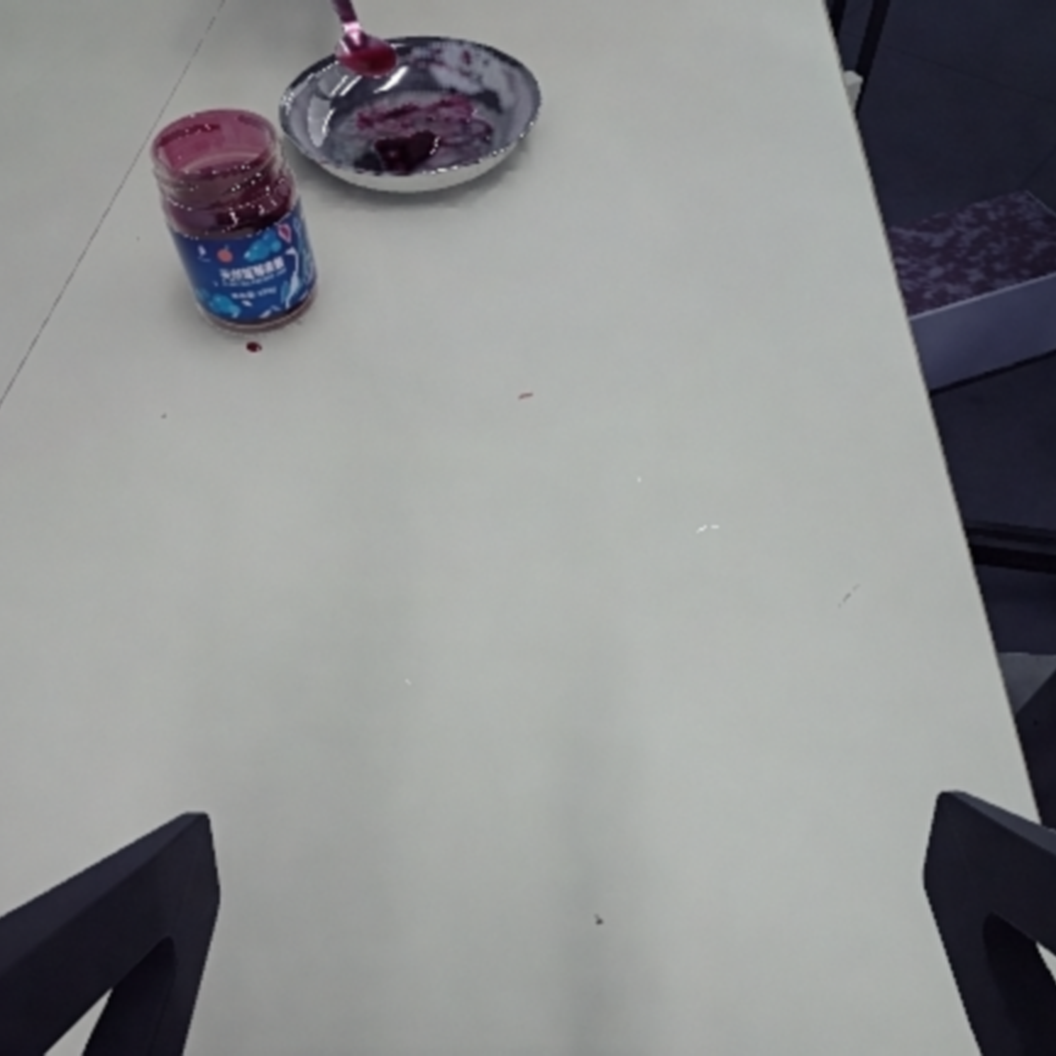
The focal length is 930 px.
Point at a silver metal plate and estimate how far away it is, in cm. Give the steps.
Pixel: (431, 101)
Endpoints: (278, 113), (540, 113)
Span in pixels = 540 − 278 = 262 px
Physical span ≈ 14.2 cm
Depth = focal length × physical span ÷ span in pixels = 930 × 14.2 ÷ 262 = 50.4 cm
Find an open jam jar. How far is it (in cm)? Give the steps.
Pixel: (262, 265)
Endpoints: (173, 242), (300, 200)
Span in pixels = √((300 − 173)² + (242 − 200)²) = 134 px
Physical span ≈ 5.7 cm
Depth = focal length × physical span ÷ span in pixels = 930 × 5.7 ÷ 134 = 39.6 cm
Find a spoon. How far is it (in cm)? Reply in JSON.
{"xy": [365, 50], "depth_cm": 48.5}
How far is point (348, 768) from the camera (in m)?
0.30
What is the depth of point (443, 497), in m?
0.37
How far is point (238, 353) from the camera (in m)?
0.43
